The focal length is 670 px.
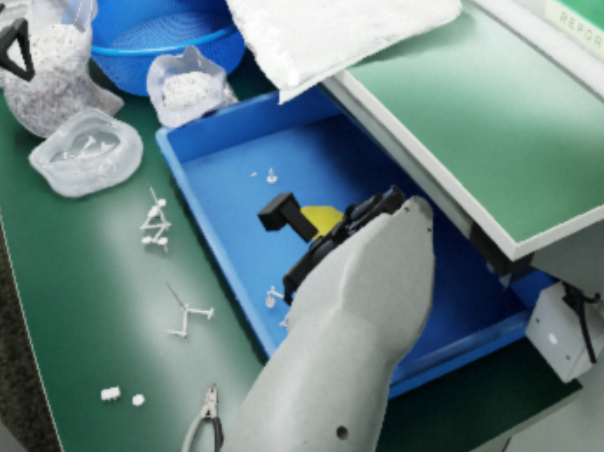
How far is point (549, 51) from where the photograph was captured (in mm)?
597

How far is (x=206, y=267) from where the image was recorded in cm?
96.2

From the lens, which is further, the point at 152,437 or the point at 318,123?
the point at 318,123

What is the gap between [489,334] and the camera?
76.9 centimetres

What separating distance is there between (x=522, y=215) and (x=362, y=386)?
0.171 meters

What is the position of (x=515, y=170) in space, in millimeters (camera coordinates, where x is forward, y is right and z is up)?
(508, 167, 46)

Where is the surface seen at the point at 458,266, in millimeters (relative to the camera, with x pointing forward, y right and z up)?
(936, 222, -55)

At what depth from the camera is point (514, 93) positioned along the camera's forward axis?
580 mm

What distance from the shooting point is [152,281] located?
0.948 metres

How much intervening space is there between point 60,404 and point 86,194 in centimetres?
39.5

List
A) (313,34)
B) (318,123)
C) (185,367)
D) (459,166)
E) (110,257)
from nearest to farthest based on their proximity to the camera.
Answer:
(459,166) < (313,34) < (185,367) < (110,257) < (318,123)

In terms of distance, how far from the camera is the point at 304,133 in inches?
45.35

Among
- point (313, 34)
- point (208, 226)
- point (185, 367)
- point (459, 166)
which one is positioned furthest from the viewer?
point (208, 226)

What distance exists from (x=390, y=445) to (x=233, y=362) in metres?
0.230

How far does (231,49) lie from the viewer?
1223mm

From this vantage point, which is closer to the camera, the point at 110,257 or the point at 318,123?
the point at 110,257

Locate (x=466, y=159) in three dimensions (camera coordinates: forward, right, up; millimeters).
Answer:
(516, 129, 54)

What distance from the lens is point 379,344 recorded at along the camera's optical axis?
1.664 feet

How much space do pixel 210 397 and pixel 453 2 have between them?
53.5 centimetres

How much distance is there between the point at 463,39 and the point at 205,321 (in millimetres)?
499

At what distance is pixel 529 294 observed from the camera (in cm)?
87.3

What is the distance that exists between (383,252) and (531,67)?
23.9cm
